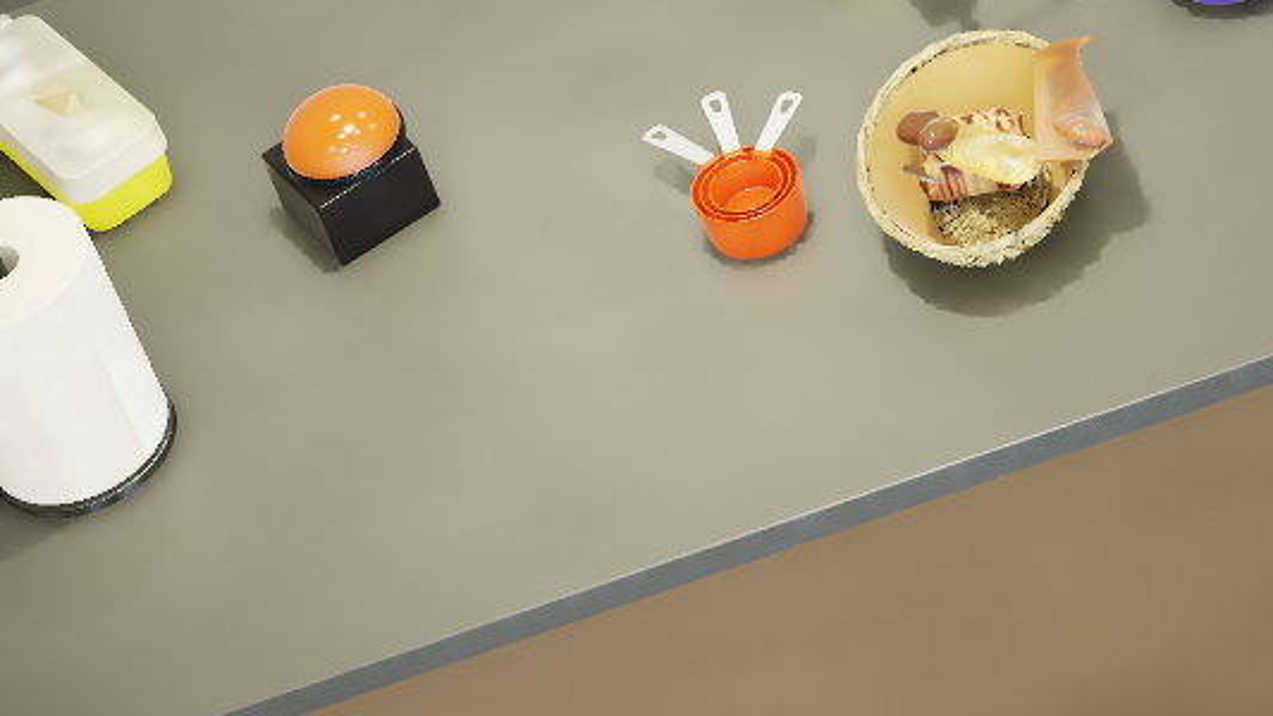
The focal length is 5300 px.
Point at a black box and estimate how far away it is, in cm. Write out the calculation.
Pixel: (342, 192)
Endpoints: (304, 100), (391, 237)
Apparent size = sqrt((391 - 304)^2 + (237 - 100)^2) = 162 px
True size ≈ 13.6 cm
Depth = focal length * true size / apparent size = 5300 * 13.6 / 162 = 444.9 cm
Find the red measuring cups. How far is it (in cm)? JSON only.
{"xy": [758, 220], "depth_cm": 425.3}
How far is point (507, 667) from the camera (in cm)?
432.9
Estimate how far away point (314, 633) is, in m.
4.103
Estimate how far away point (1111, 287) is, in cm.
415.7
